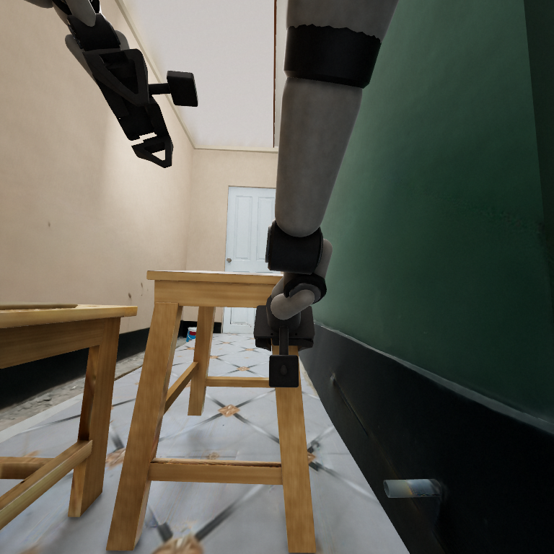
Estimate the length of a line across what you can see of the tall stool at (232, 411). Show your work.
Physical size ~ 32.8 cm
Edges: (133, 410), (303, 412)
Size in the image = sqrt((303 - 133)**2 + (412 - 410)**2) = 170 px
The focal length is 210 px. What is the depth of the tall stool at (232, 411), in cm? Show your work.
Distance = focal length * physical size / size in the image = 210 * 32.8 / 170 = 40.5 cm
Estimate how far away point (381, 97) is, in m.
0.661
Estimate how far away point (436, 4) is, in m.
0.443
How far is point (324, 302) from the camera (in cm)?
128.6
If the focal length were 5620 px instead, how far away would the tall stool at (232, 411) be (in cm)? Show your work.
Distance = focal length * physical size / size in the image = 5620 * 32.8 / 170 = 1084.3 cm
